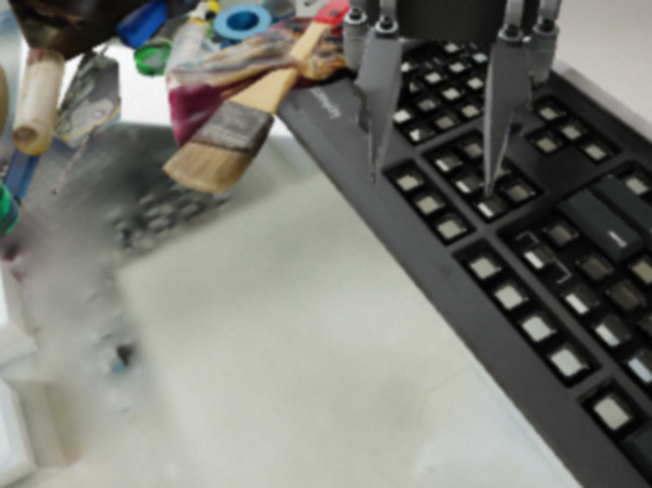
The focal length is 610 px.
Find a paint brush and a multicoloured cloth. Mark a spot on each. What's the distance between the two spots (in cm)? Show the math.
Paint brush: at (197, 160), depth ≈ 36.2 cm
Multicoloured cloth: at (206, 83), depth ≈ 39.4 cm
Gap across the image ≈ 5.1 cm
Depth gap = 39.4 − 36.2 = 3.2 cm
Distance = √(gap across the image² + depth gap²) = √(5.1² + 3.2²) = 6.0 cm
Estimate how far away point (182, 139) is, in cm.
37.8
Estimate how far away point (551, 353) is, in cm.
26.8
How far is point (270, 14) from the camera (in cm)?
45.8
